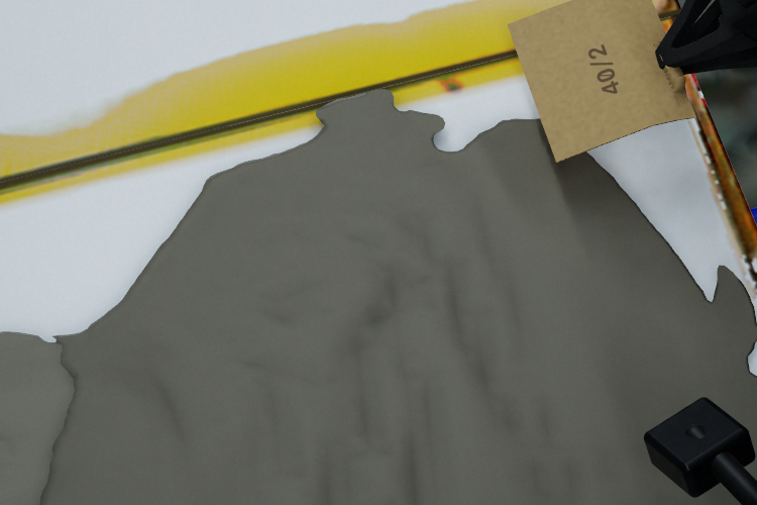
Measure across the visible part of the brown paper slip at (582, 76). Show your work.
Actual size ≈ 8.2 cm
Edge pixels: (532, 95), (654, 51)
Size in pixels = sqrt((654 - 532)^2 + (95 - 51)^2) = 130 px
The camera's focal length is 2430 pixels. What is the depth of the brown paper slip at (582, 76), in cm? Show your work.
Distance from the camera = focal length * actual size / size in pixels = 2430 * 8.2 / 130 = 153.3 cm
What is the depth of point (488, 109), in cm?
160.4
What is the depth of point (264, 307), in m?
1.473
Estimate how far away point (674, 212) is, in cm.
155.3
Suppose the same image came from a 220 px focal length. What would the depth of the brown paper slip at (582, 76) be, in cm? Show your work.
Distance from the camera = focal length * actual size / size in pixels = 220 * 8.2 / 130 = 13.9 cm
